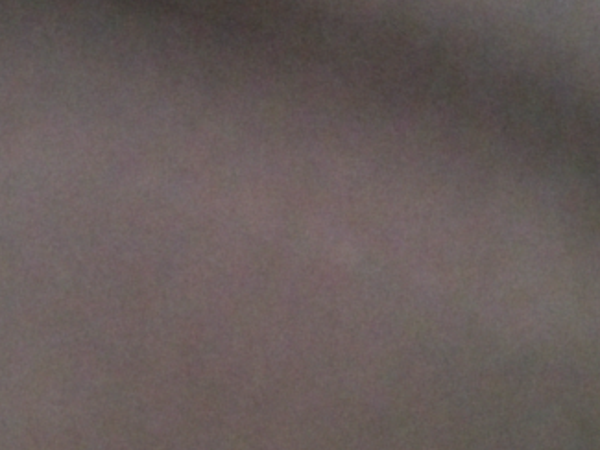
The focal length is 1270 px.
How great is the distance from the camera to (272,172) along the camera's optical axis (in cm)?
53.2

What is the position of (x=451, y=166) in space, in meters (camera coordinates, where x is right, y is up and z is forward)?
(0.069, 0.027, 0.581)

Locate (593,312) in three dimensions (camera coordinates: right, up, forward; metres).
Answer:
(0.129, -0.038, 0.565)

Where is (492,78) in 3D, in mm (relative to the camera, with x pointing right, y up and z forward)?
(95, 73, 630)

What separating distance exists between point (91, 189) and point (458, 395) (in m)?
0.166

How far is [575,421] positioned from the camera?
1.718 feet

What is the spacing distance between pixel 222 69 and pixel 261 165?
0.052 meters

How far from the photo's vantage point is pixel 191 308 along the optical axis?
0.475m

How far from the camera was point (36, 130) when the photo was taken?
493mm

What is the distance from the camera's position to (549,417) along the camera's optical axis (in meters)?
0.519

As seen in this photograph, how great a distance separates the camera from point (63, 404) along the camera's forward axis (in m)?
0.431

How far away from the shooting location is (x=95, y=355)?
44.7 centimetres

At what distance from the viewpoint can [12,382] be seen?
42.7cm

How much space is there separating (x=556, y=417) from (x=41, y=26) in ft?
0.874

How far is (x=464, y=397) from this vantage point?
50.6 cm
